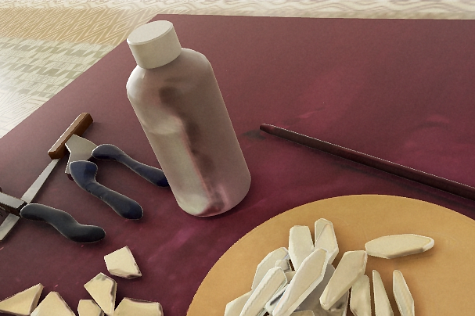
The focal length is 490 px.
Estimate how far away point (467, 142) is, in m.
0.360
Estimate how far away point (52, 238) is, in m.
0.404
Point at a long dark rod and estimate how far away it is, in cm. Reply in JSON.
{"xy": [391, 168], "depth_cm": 34.8}
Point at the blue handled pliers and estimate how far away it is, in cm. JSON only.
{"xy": [87, 172], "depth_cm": 43.9}
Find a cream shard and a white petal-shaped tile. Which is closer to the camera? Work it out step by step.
Cream shard: at (99, 289), depth ≈ 33.4 cm
White petal-shaped tile: at (312, 275), depth ≈ 27.8 cm
Comparison: 27.8 < 33.4
Closer: white petal-shaped tile
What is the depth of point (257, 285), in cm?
30.1
